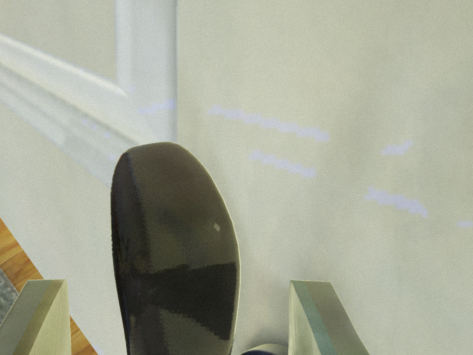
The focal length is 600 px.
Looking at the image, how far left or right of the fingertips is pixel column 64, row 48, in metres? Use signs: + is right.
-0.06
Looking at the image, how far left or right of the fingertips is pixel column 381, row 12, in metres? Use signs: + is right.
+0.04
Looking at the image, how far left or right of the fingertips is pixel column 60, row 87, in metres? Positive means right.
-0.07
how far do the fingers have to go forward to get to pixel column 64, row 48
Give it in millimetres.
181
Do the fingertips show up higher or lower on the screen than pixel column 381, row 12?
lower
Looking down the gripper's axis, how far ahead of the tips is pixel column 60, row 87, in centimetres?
22
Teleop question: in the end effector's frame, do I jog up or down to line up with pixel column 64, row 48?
up
